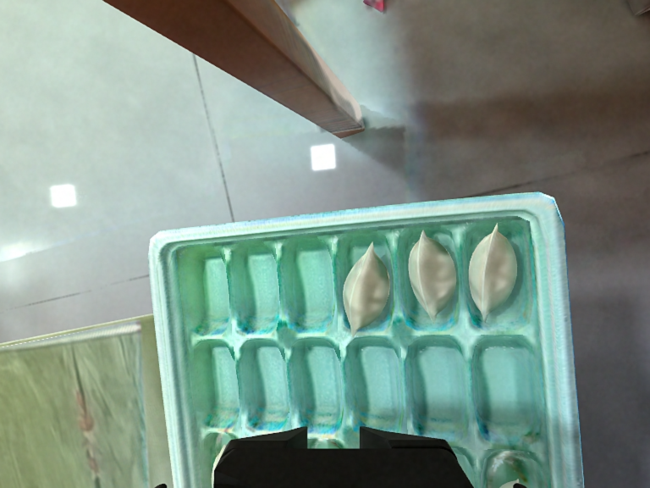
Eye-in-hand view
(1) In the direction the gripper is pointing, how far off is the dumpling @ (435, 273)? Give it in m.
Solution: approximately 0.019 m
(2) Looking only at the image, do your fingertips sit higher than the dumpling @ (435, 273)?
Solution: no
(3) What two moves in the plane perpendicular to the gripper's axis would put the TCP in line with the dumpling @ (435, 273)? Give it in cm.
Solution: 5.5 cm right and 8.0 cm up
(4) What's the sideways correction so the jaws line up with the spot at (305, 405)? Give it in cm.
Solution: 1.7 cm left
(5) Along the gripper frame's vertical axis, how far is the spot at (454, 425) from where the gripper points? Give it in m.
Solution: 0.010 m down
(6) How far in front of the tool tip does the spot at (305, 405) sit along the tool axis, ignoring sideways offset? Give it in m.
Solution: approximately 0.065 m
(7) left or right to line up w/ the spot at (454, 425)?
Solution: right
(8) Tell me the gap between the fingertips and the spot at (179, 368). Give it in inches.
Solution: approximately 4.6 in
